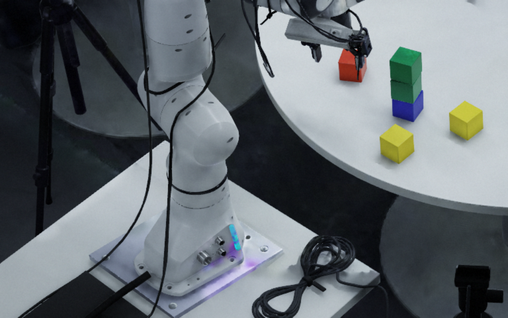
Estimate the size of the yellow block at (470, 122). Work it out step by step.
Real span ≈ 7.9 cm
Edges: (450, 111), (482, 129)
Span in the image = √((482 - 450)² + (129 - 111)²) = 37 px
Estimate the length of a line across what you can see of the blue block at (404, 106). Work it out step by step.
Real span ≈ 6.6 cm
Edges: (392, 107), (423, 105)
Span in the image = √((423 - 392)² + (107 - 105)²) = 31 px
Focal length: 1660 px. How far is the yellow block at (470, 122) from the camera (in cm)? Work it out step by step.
Distance = focal length · real span / span in the image = 1660 · 7.9 / 37 = 354.4 cm
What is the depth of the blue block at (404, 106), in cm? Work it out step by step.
Distance = focal length · real span / span in the image = 1660 · 6.6 / 31 = 353.4 cm
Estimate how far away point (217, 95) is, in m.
4.671
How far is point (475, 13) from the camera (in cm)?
368.5
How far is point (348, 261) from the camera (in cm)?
315.6
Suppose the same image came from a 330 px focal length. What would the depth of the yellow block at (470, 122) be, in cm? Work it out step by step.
Distance = focal length · real span / span in the image = 330 · 7.9 / 37 = 70.5 cm
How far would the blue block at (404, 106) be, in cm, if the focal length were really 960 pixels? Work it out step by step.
Distance = focal length · real span / span in the image = 960 · 6.6 / 31 = 204.4 cm
